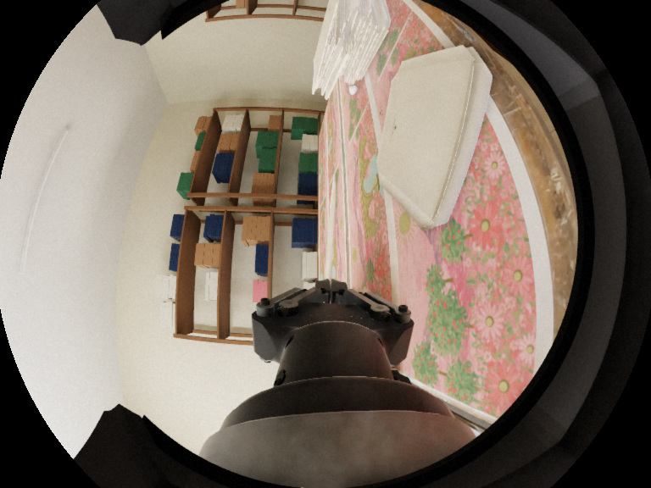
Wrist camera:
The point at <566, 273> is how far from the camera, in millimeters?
83mm, roughly.

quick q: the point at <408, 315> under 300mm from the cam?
Yes.

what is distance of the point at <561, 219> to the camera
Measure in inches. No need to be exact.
Its depth is about 3in.

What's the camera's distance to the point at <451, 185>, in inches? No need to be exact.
It's roughly 8in from the lens.

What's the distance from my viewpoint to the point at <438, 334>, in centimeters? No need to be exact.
It's about 21cm away.

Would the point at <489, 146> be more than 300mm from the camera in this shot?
No.

